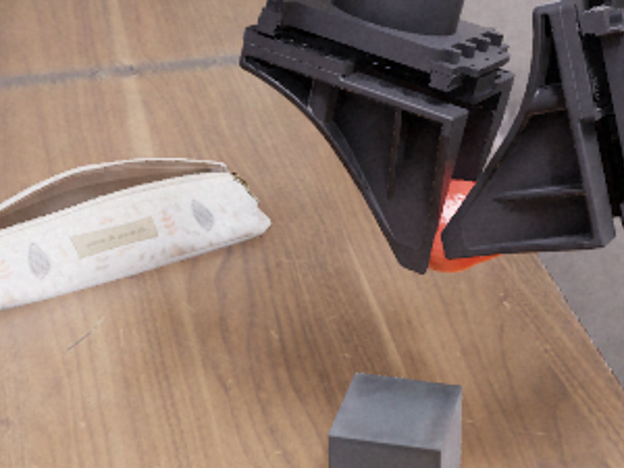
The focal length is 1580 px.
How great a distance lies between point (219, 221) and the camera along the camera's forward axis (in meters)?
0.98

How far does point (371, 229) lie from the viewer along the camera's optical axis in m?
1.00

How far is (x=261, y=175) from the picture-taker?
3.497 feet

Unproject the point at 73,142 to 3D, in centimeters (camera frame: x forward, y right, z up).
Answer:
(111.8, -16.7, 6.4)

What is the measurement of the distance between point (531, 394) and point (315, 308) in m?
0.15

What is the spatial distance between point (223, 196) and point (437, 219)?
1.062ft

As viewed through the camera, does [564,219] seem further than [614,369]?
No

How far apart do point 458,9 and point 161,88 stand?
548 millimetres

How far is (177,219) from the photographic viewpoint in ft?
3.16

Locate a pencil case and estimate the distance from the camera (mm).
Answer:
(121, 204), 954 mm

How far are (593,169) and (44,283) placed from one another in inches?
15.84

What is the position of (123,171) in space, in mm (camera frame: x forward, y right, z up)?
(1012, -119, 40)

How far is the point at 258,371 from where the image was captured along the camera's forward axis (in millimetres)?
859

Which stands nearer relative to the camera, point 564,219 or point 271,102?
point 564,219

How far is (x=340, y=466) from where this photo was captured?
72.5 cm

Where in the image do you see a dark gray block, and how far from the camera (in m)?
[377,450], 0.714 m

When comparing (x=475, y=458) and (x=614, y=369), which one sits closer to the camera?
(x=475, y=458)

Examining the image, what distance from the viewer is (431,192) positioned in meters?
0.68

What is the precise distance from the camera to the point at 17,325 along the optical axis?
90.8 cm
